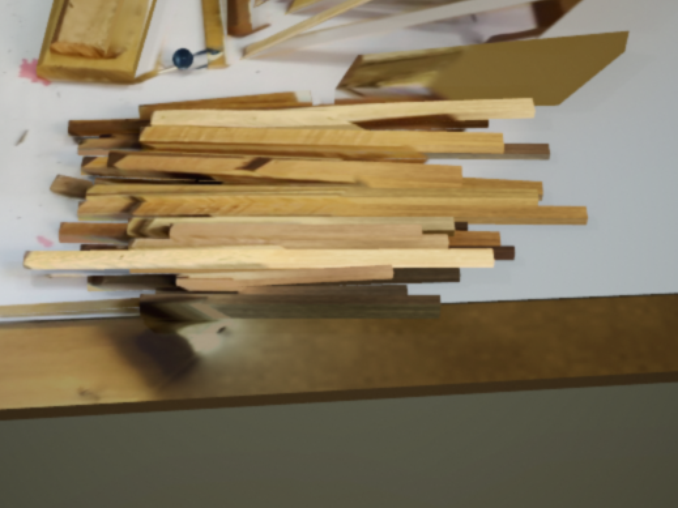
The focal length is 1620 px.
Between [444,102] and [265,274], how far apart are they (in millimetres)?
330

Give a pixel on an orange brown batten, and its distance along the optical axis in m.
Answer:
(324, 171), 1.733 m

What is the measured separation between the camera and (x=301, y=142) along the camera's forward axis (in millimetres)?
1773

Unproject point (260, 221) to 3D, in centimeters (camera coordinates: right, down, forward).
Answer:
(-8.2, -3.4, 168.9)

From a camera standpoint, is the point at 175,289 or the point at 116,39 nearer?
the point at 175,289

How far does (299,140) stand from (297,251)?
0.165 meters

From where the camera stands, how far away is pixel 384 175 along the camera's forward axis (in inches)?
68.18

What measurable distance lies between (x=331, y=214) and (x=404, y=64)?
239 mm

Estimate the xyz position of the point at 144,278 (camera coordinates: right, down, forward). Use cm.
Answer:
(-19.7, 2.5, 164.3)

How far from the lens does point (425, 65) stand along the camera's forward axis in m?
1.852

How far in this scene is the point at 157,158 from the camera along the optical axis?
1.737m

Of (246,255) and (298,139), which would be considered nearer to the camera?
(246,255)

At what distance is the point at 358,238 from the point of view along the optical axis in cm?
167.2

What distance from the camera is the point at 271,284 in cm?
164.2

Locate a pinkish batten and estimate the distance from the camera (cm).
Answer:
(380, 244), 167.4 cm

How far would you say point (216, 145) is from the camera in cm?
177.4

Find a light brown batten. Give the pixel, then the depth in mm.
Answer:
(335, 139), 1780 mm

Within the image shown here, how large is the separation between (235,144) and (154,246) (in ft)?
0.579

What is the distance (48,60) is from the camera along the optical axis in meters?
1.854

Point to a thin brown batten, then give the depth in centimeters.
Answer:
(128,304), 162.7 centimeters
